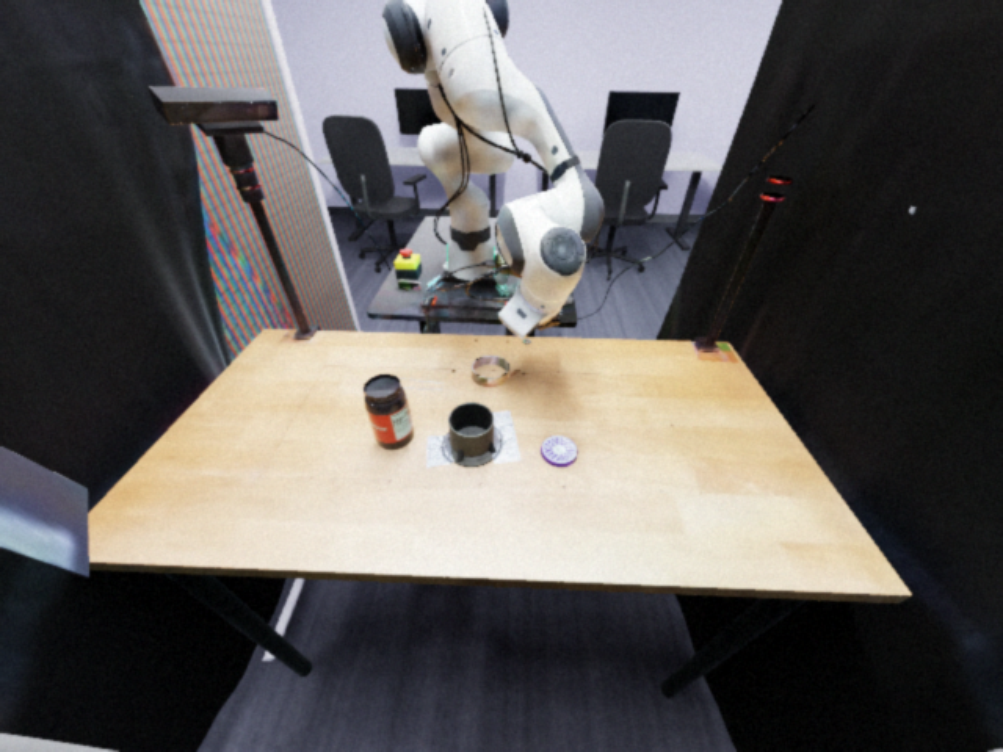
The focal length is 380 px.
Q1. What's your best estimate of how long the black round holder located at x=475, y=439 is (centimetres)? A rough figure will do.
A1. 11 cm, roughly.

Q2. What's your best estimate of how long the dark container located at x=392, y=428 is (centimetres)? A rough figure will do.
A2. 14 cm, roughly.

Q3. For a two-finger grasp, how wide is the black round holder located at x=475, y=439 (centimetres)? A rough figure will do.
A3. Around 7 cm across.

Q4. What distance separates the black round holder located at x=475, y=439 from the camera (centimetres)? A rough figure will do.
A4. That's 63 cm.

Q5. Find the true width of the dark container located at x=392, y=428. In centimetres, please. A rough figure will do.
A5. It's about 7 cm across.

